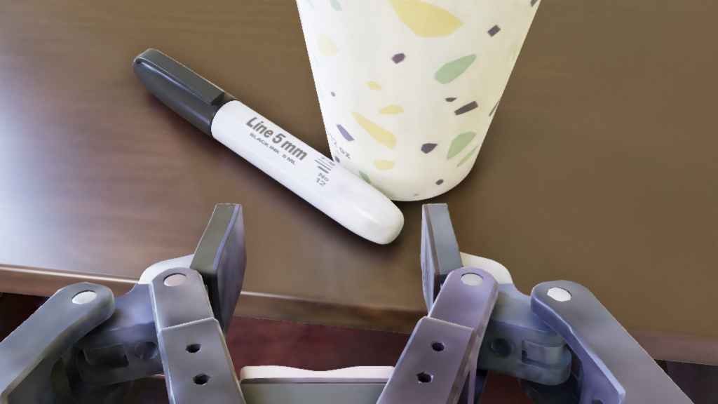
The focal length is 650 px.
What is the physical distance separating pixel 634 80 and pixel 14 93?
270 mm

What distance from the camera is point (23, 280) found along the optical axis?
0.773ft

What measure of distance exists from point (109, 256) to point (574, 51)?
0.216m

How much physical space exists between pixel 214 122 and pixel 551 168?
0.133 metres

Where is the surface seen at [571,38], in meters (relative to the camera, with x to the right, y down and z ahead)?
(0.098, -0.076, 0.302)

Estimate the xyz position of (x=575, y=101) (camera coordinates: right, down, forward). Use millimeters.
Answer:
(92, -43, 280)

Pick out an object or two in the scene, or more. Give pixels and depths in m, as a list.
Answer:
- white marker (291,162): 0.240 m

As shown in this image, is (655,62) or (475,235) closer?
(475,235)

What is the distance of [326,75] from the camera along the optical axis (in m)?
0.206

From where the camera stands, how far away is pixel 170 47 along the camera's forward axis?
30.0 centimetres

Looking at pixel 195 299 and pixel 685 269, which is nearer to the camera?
pixel 195 299

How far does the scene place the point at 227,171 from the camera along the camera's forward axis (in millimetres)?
259

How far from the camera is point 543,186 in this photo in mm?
254

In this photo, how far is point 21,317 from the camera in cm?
35.2

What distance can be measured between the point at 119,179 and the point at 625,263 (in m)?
0.194

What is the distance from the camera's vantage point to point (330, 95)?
8.42 inches

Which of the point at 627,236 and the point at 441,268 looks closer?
the point at 441,268

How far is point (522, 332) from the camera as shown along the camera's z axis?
0.469ft
